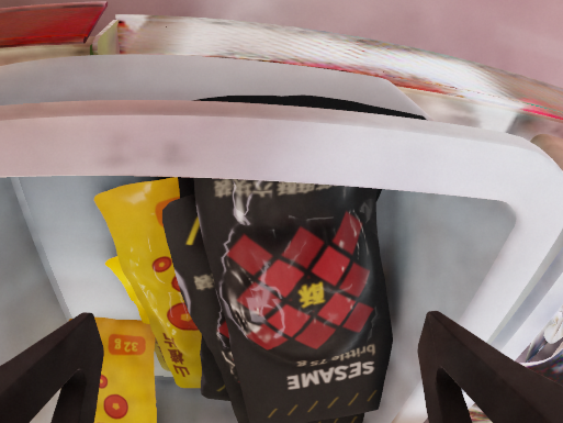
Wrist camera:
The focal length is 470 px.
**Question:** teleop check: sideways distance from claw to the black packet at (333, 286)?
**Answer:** 3.0 cm right, roughly.

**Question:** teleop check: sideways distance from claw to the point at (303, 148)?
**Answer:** 1.1 cm right, roughly.

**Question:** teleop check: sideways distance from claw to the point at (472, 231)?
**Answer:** 7.4 cm right, roughly.

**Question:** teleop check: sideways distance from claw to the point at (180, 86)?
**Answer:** 2.8 cm left, roughly.

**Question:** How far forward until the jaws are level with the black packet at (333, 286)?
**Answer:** About 7.4 cm, forward only.

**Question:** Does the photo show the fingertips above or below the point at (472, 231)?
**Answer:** In the photo, the fingertips are below the point at (472, 231).

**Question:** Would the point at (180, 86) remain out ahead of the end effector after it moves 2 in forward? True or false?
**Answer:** true

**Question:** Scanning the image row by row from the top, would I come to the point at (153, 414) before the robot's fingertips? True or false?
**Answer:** False.

